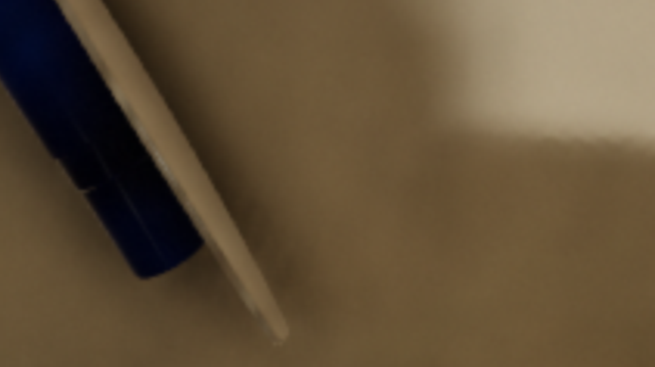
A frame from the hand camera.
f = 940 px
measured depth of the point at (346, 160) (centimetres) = 10.5
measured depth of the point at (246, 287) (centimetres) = 10.5
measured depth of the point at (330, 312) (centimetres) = 11.3
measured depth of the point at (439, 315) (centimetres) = 11.0
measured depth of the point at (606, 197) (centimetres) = 10.0
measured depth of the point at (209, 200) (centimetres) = 10.5
